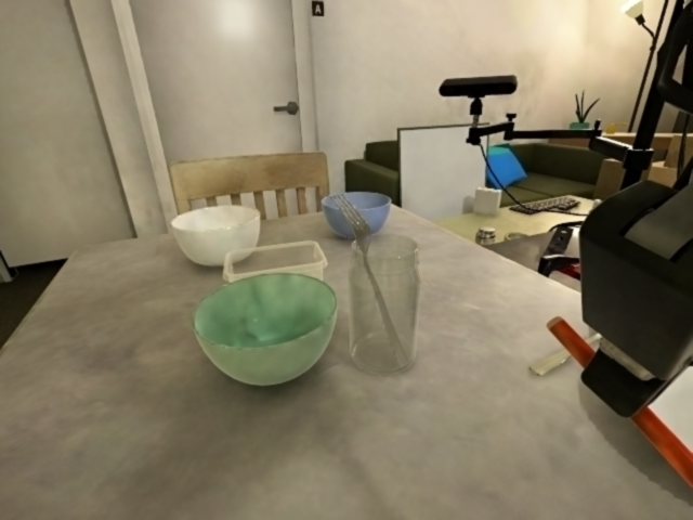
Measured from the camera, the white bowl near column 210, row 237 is 58 cm away.
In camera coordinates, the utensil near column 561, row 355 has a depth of 39 cm.
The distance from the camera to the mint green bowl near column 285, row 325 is 44 cm.
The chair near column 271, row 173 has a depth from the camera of 98 cm.
